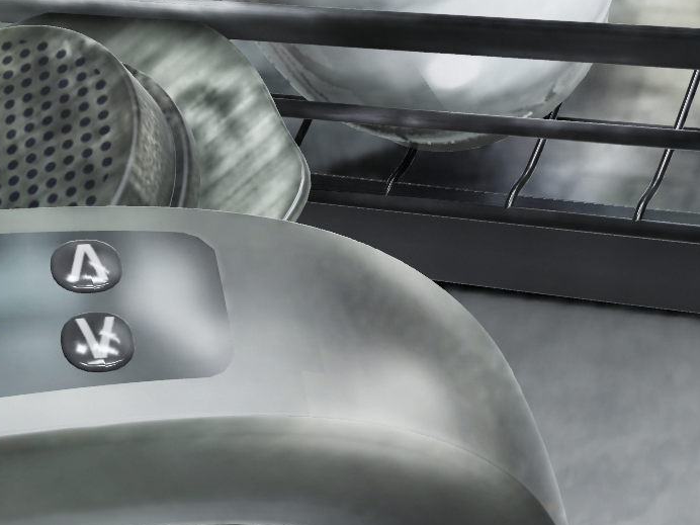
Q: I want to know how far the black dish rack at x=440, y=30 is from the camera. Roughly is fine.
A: 44cm
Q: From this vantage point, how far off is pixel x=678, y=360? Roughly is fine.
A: 53cm
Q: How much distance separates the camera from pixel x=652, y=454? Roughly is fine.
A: 52cm
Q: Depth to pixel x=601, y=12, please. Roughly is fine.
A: 50cm
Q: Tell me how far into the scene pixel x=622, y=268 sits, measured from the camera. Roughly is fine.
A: 52cm
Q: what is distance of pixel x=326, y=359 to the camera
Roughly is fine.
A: 32cm
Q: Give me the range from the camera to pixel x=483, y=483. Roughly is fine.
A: 33cm
